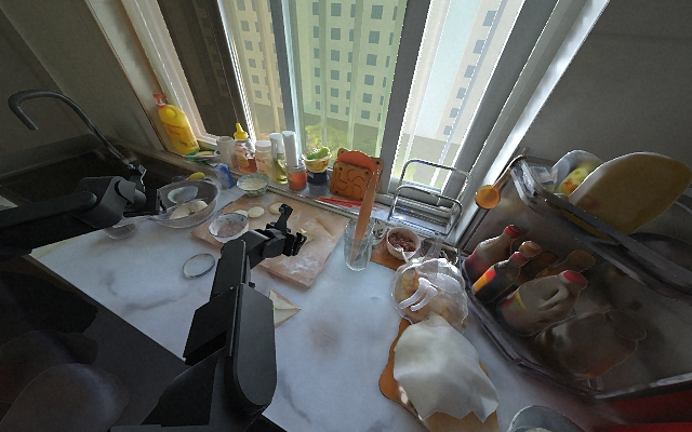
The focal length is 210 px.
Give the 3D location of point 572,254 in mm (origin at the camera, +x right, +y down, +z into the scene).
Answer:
(509, 86, 472)

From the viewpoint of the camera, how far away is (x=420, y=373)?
404 millimetres

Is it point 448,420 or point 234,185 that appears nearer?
point 448,420

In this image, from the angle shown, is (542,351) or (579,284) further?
(542,351)

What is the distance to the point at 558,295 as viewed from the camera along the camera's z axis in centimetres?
42.6

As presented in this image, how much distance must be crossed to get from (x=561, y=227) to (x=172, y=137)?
1474 mm

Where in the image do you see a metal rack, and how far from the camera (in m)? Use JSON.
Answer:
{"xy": [453, 220], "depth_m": 0.697}

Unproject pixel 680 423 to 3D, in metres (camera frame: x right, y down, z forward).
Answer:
(0.534, 0.332, 0.336)

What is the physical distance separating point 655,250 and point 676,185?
0.085 m

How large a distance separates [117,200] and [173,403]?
0.463 m

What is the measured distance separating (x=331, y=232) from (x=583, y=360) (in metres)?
0.665

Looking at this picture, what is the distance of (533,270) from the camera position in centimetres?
57.0

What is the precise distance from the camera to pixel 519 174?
463 mm

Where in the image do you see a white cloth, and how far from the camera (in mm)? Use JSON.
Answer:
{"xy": [427, 376], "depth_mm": 398}

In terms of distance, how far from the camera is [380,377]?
463 millimetres

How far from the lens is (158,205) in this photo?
572mm

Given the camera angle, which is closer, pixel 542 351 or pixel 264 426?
pixel 542 351

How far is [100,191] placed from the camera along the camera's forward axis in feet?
1.454

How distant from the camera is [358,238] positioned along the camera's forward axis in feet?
2.003

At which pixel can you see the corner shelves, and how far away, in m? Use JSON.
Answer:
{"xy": [548, 213], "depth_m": 0.368}
